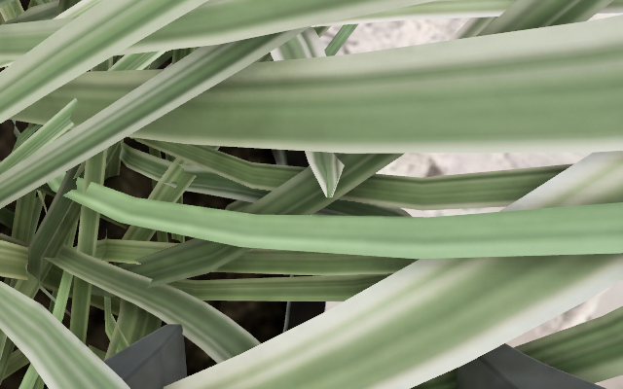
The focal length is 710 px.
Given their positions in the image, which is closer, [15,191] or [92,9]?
[92,9]

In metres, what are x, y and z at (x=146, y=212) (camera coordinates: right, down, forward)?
(-0.028, 0.003, 0.123)

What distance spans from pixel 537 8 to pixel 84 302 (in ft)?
0.35

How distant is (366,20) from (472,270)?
0.148 ft

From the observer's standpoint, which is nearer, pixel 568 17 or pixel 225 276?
pixel 568 17

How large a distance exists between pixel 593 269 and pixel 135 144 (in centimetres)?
13.4

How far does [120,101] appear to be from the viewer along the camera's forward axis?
0.10 meters

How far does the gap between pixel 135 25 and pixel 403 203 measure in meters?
0.05

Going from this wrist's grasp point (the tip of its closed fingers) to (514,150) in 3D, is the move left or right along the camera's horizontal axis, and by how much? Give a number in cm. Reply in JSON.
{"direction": "right", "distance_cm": 2.2}

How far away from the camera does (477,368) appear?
0.09m

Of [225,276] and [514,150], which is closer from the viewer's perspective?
[514,150]

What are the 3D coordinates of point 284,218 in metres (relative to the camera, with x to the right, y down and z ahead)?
(-0.004, 0.003, 0.101)

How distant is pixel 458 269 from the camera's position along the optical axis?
0.287ft

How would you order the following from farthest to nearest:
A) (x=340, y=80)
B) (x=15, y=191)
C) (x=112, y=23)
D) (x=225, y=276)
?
(x=225, y=276), (x=15, y=191), (x=340, y=80), (x=112, y=23)

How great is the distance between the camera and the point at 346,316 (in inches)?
3.68

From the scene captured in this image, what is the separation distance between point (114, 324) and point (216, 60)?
0.230 ft

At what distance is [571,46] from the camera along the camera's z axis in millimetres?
71

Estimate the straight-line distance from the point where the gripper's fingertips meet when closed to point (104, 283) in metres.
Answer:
0.04

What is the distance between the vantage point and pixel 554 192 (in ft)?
0.27

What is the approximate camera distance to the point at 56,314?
5.56 inches

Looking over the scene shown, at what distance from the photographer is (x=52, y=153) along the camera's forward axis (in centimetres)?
11.1

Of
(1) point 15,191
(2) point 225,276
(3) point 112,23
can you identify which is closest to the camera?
(3) point 112,23

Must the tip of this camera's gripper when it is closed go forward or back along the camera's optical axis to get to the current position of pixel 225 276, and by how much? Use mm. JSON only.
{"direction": "forward", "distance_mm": 55}

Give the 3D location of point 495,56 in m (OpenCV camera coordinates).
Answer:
(0.020, -0.015, 0.076)

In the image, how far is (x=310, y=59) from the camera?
9.1 cm

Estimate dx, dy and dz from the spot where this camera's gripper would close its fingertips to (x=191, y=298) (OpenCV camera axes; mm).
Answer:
(-21, -9, 3)
